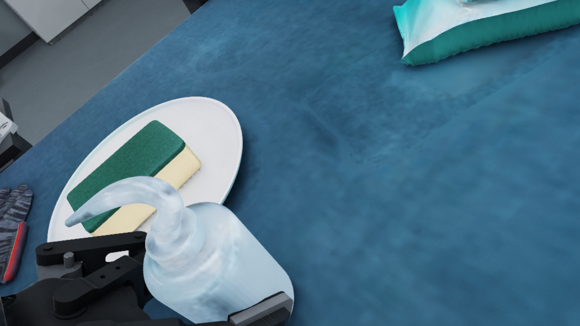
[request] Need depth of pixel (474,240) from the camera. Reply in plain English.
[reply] From where the picture was taken, pixel (474,240) is about 8.8 inches away.
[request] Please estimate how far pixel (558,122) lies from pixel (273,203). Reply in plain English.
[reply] The straight-line distance between pixel (558,122) and pixel (273,203) is 7.4 inches.
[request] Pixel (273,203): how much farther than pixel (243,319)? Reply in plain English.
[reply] Pixel (273,203) sits deeper in the scene than pixel (243,319), by 4.2 inches.
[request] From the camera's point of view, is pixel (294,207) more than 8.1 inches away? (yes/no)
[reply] yes
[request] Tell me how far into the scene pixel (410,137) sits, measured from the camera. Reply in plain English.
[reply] Seen from the camera, pixel (410,137) lies at a depth of 11.2 inches.
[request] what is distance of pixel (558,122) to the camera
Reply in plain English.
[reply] Pixel (558,122) is at a depth of 9.8 inches.
